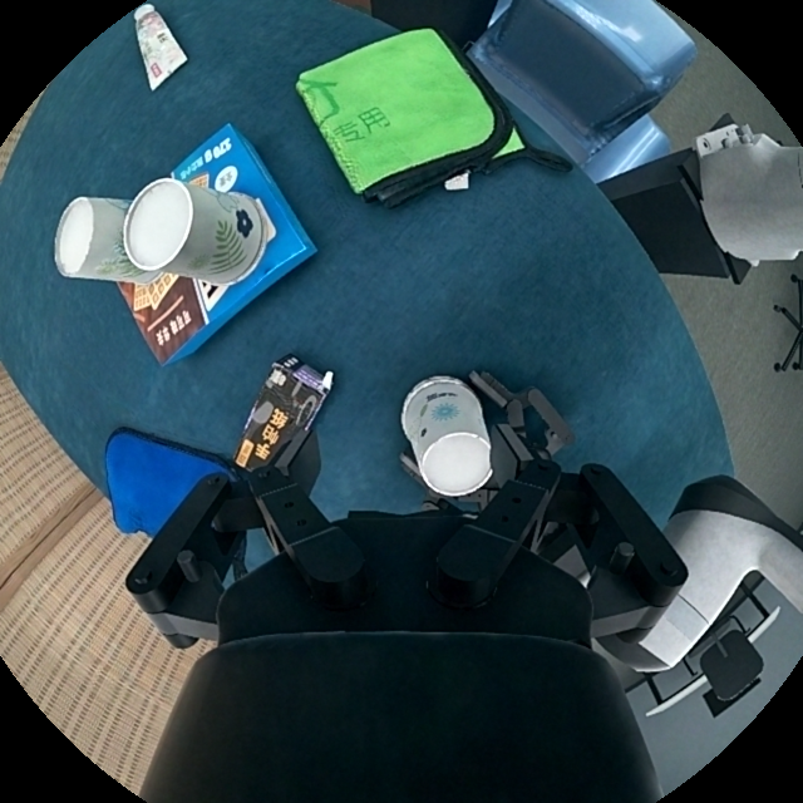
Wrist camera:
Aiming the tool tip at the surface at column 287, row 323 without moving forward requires 10.1cm left and 4.7cm up.
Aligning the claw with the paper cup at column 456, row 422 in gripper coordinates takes 3.4cm right and 1.3cm down.
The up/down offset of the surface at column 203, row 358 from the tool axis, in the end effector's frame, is 2.0cm up.
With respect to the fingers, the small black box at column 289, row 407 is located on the left.
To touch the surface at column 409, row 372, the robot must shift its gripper 0.4cm right, 0.2cm up and 13.7cm forward.
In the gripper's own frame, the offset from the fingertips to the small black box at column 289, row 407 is 9.4cm left, 1.9cm down and 10.2cm forward.
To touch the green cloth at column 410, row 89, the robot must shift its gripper 0.5cm right, 24.5cm up and 10.5cm forward.
